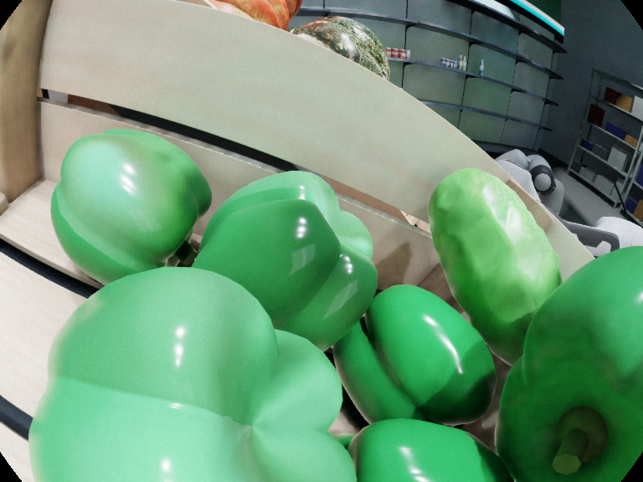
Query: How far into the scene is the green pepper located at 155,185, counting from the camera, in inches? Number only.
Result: 2.9
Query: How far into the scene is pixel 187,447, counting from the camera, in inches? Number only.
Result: 0.8
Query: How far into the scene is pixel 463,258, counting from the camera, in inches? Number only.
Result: 4.0
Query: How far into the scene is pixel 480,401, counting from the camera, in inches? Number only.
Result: 2.8
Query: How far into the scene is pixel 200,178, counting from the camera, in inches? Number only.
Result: 3.9
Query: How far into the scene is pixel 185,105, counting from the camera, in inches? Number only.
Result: 4.1
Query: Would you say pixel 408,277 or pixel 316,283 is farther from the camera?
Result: pixel 408,277
